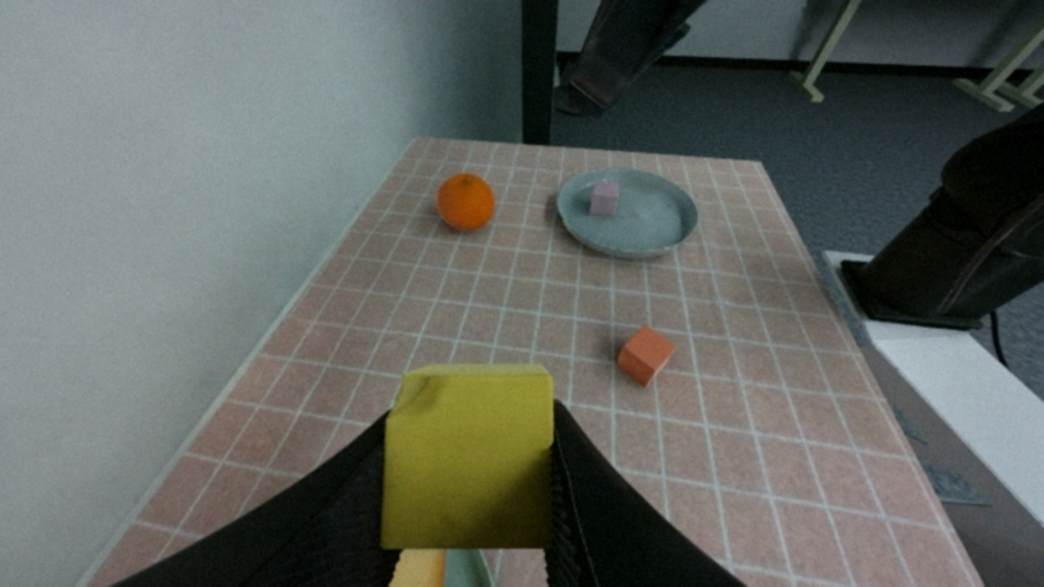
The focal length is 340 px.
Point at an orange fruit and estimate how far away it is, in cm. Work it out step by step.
Pixel: (465, 200)
Edges: (445, 180), (487, 222)
Span in the image = sqrt((487 - 445)^2 + (222 - 180)^2) = 59 px
Actual span: about 7.2 cm
Distance from the camera = focal length * actual span / span in the image = 340 * 7.2 / 59 = 41.5 cm
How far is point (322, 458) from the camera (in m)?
0.277
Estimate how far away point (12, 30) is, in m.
0.179
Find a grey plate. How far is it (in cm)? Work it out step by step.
Pixel: (639, 212)
Edges: (557, 205), (698, 219)
Span in the image = sqrt((698 - 557)^2 + (219 - 205)^2) = 142 px
Actual span: about 18.2 cm
Distance from the camera = focal length * actual span / span in the image = 340 * 18.2 / 142 = 43.6 cm
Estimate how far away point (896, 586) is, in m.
0.225
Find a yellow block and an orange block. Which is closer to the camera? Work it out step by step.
Yellow block: at (432, 492), depth: about 6.8 cm
Orange block: at (647, 351), depth: about 29.8 cm
Compare the depths: 6.8 < 29.8
Answer: yellow block
